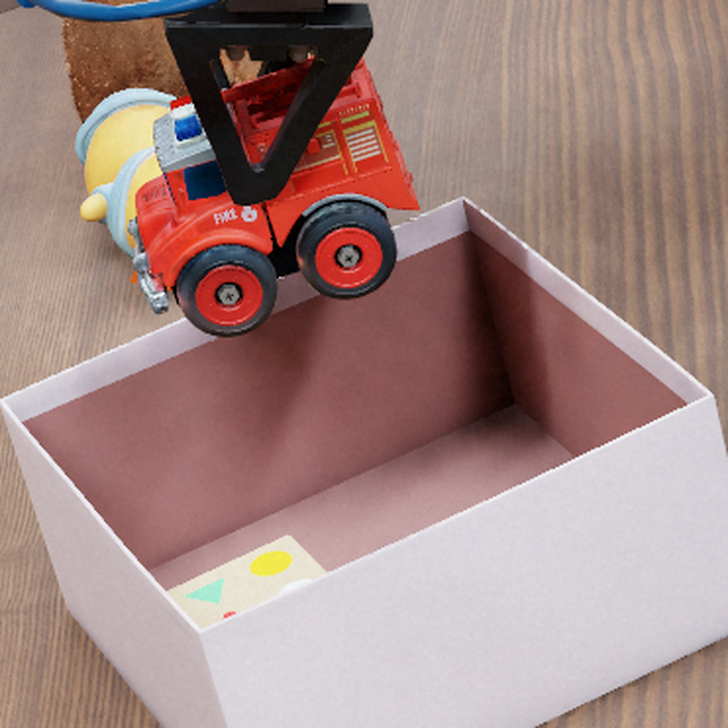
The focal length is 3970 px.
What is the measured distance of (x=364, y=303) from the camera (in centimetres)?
144.6

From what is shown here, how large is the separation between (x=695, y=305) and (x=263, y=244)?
10.16 inches

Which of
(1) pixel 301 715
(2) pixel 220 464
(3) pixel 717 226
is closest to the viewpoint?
(1) pixel 301 715

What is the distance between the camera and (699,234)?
157.2 centimetres

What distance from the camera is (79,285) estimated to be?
1.656 m

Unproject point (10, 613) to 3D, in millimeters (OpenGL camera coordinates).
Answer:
(-129, -91, -1453)

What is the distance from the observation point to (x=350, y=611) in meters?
1.265

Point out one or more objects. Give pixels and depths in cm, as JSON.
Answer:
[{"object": "red toy fire truck", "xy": [201, 222], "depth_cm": 132.2}]

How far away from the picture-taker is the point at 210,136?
51.22 inches

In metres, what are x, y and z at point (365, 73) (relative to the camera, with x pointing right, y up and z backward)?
(0.001, 0.097, -1.330)

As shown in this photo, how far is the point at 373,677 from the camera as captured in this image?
4.200 feet

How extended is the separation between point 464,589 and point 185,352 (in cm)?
18.8

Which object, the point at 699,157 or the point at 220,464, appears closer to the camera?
the point at 220,464

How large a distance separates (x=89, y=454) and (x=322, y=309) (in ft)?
0.329

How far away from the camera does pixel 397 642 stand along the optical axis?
1.278 meters

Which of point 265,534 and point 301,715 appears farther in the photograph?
point 265,534

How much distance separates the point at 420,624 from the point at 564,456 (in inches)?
7.40

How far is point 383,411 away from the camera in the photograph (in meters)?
1.467
